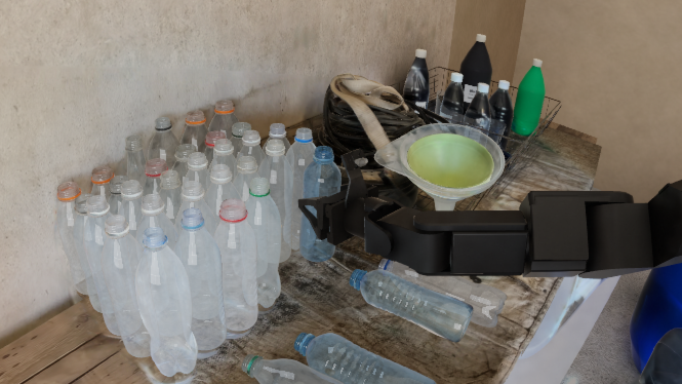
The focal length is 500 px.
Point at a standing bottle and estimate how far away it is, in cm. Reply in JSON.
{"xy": [171, 310], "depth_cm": 58.5}
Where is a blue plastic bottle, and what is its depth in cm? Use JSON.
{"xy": [315, 179], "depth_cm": 75.4}
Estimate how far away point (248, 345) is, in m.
0.72
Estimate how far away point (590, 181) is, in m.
1.21
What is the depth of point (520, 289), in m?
0.83
